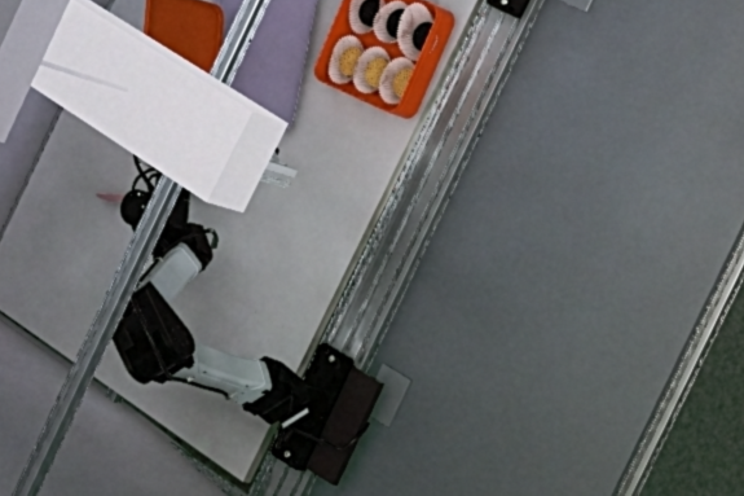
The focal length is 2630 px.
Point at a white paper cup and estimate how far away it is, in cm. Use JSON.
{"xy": [421, 16], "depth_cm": 425.4}
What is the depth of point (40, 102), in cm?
464.9
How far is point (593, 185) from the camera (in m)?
4.054
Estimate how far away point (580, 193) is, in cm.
406.4
